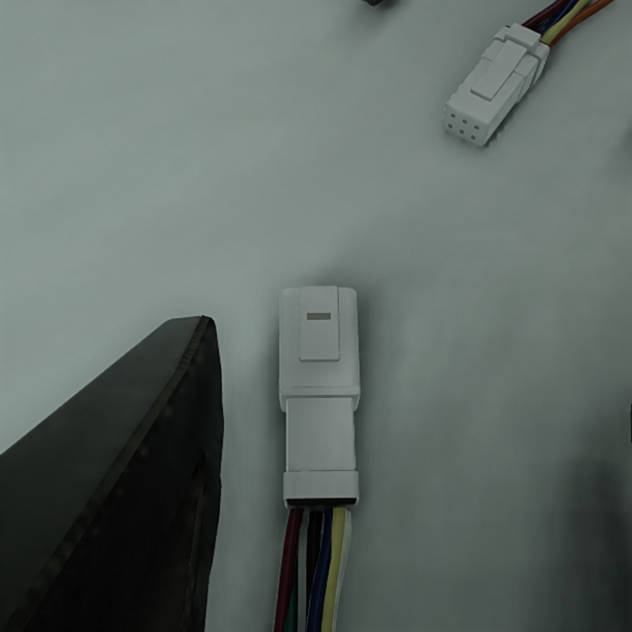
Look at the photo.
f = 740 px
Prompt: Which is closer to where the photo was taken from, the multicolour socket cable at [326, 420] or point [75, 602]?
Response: Point [75, 602].

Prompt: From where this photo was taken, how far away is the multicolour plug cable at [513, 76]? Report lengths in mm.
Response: Roughly 113 mm.

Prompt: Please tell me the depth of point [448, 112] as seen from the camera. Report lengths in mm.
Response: Roughly 111 mm.

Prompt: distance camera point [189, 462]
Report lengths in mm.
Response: Roughly 61 mm.

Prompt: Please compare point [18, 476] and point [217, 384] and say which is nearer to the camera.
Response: Point [18, 476].

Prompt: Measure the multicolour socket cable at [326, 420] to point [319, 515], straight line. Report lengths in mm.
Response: Roughly 11 mm.

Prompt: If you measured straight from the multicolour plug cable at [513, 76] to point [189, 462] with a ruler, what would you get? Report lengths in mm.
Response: Roughly 82 mm.

